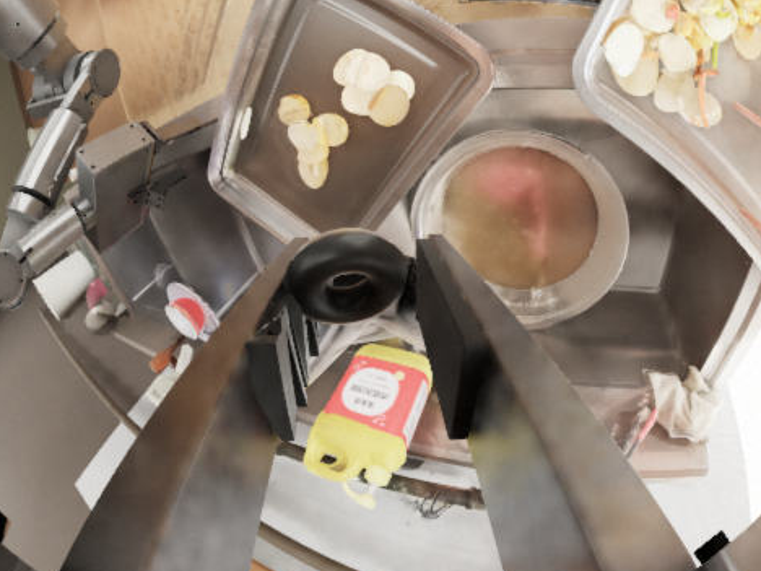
end effector to the metal tray at (309, 4) axial (centimeters) = 27.5
end effector lateral offset to the metal tray at (309, 4) (centimeters; count right as positive) = -6.1
the yellow jug at (360, 428) lateral displacement from the fingertips (centimeters; positive means right) = -2.0
the pale vegetable slice at (631, 41) left or right of hand = right
fingertips to the yellow jug at (360, 428) along approach axis (centimeters) = 24.7
TCP to the vegetable slice at (358, 101) along tool axis (centimeters) = 28.6
L/R offset from the fingertips to the vegetable slice at (358, 101) (centimeters; count right as positive) = -1.1
